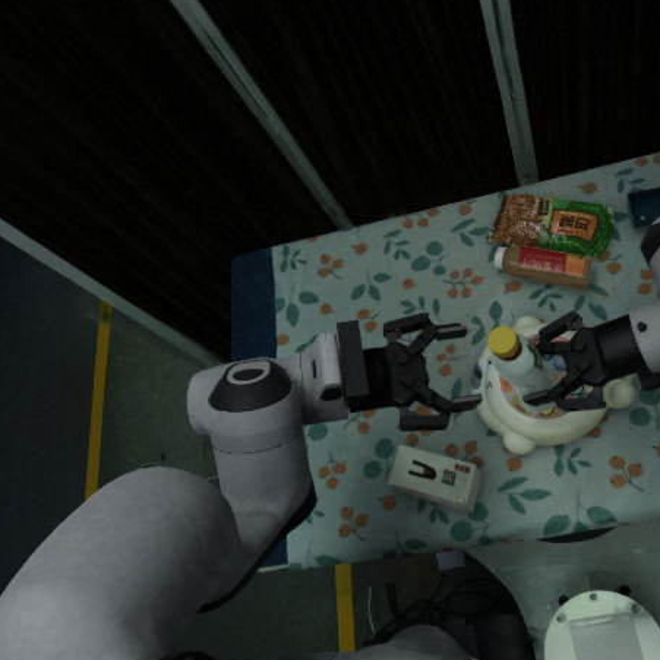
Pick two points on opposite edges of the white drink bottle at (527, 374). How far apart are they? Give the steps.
True size ~ 5.1 cm
Edges: (512, 386), (544, 362)
Size in pixels = sqrt((544 - 512)**2 + (386 - 362)**2) = 40 px
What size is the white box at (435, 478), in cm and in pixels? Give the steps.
True size ~ 13.6 cm
Edges: (392, 466), (478, 490)
Size in pixels = sqrt((478 - 392)**2 + (490 - 466)**2) = 89 px
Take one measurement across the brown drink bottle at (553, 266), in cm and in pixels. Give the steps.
True size ~ 14.8 cm
Edges: (503, 257), (591, 274)
Size in pixels = sqrt((591 - 503)**2 + (274 - 257)**2) = 90 px
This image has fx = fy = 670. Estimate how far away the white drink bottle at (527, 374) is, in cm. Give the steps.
Distance from the camera = focal length * true size / size in pixels = 670 * 5.1 / 40 = 85.4 cm
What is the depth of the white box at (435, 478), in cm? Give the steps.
Distance from the camera = focal length * true size / size in pixels = 670 * 13.6 / 89 = 102.4 cm
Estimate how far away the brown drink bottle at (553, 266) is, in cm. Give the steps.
Distance from the camera = focal length * true size / size in pixels = 670 * 14.8 / 90 = 110.2 cm
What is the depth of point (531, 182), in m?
1.98
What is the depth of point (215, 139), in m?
1.38
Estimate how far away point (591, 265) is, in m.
1.12
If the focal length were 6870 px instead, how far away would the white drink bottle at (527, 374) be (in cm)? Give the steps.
Distance from the camera = focal length * true size / size in pixels = 6870 * 5.1 / 40 = 875.9 cm
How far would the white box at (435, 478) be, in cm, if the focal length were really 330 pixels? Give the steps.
Distance from the camera = focal length * true size / size in pixels = 330 * 13.6 / 89 = 50.4 cm
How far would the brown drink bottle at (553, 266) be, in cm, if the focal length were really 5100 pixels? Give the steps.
Distance from the camera = focal length * true size / size in pixels = 5100 * 14.8 / 90 = 838.7 cm
